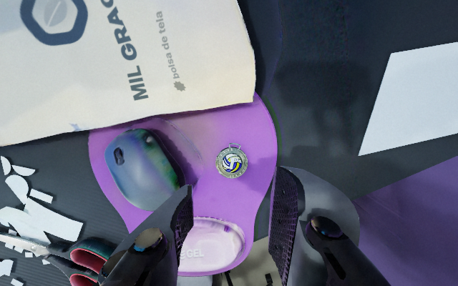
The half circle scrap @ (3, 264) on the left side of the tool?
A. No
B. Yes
B.
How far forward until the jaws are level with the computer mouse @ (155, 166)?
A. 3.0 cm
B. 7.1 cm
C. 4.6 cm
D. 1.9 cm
A.
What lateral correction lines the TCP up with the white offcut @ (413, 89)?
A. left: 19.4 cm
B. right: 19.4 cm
B.
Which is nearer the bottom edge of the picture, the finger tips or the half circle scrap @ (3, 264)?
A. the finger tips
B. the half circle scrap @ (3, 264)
B.
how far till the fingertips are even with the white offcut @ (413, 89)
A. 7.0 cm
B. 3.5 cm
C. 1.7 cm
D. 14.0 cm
A.
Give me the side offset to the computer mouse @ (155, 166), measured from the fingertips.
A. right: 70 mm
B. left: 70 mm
B.
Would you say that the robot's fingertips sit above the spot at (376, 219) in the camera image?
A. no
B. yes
B.
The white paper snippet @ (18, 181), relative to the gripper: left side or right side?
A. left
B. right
A.
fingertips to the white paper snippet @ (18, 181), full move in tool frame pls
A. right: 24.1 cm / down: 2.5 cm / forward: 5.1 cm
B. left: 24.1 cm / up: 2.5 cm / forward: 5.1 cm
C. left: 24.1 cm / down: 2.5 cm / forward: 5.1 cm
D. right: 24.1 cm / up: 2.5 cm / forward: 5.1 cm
C.
